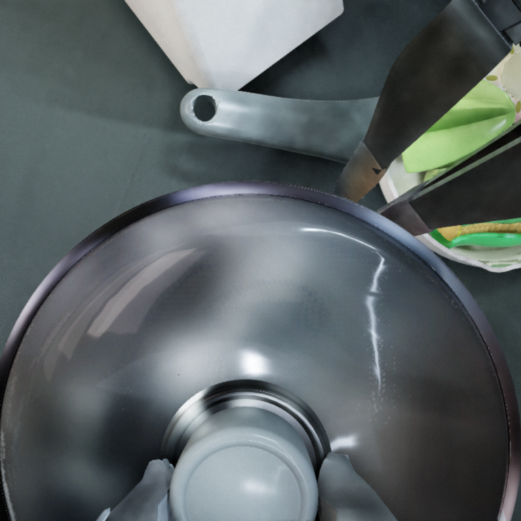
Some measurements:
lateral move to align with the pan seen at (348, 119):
Right 1.7 inches
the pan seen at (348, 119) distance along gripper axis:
7.0 inches
